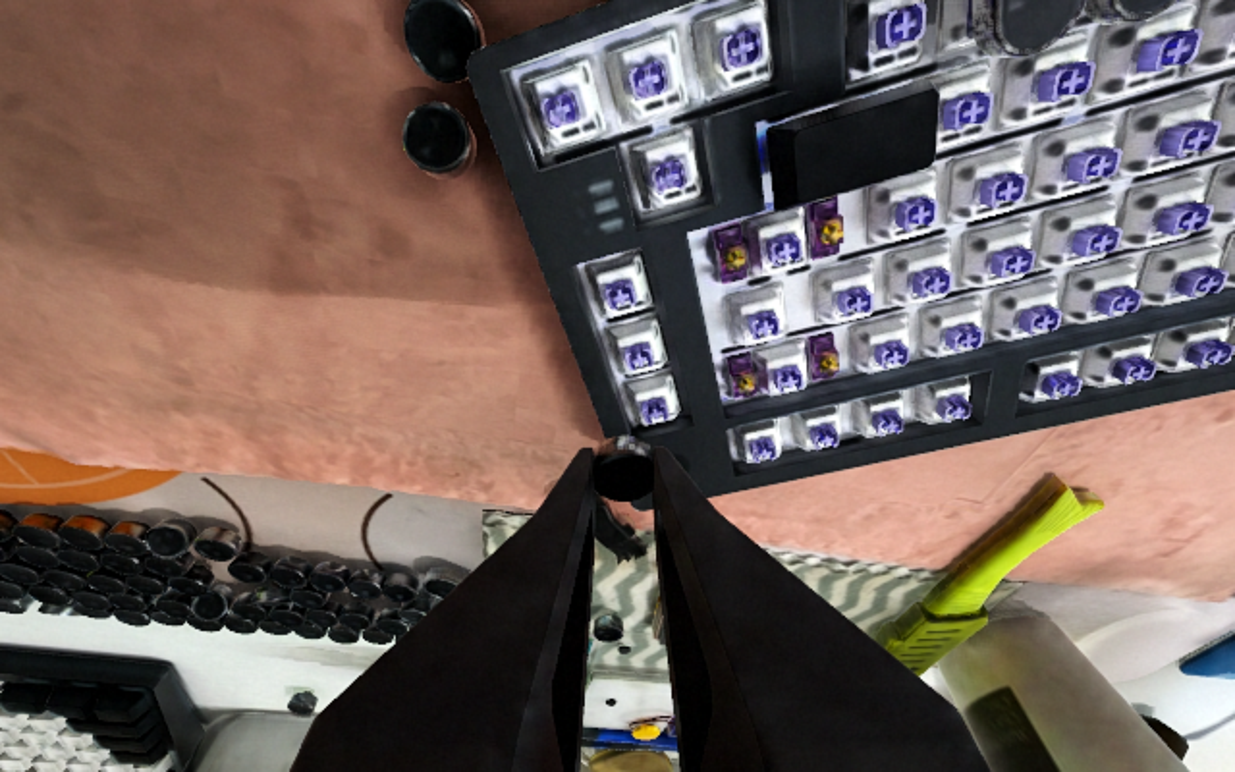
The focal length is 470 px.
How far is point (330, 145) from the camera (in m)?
0.124
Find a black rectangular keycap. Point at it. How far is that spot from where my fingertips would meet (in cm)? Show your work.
Where the fingertips would meet: at (623, 467), depth ≈ 11.6 cm
Black rectangular keycap: at (838, 155), depth ≈ 9.4 cm
Ahead = object depth − fingertip depth = 9.4 − 11.6 = -2.2 cm
Right of the fingertips ≈ 4.3 cm
Down from the fingertips ≈ -6.6 cm
Straight-line distance = √(ahead² + right² + down²) = √((-2.2)² + 4.3² + (-6.6)²) = 8.2 cm
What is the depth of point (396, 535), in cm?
22.0
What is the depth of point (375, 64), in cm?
11.4
